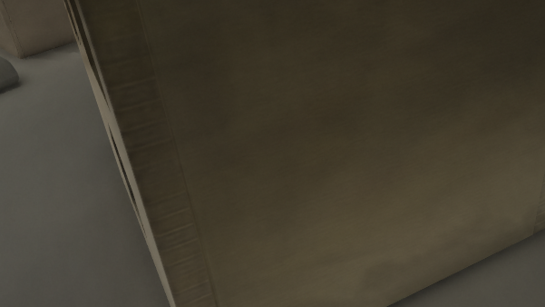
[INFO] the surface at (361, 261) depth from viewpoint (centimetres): 15.3
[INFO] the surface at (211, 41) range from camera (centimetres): 10.4
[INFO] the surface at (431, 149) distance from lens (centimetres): 14.5
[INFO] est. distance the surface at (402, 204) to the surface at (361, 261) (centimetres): 2.1
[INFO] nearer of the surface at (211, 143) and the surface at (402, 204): surface at (211, 143)
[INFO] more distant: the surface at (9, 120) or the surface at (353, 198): surface at (9, 120)
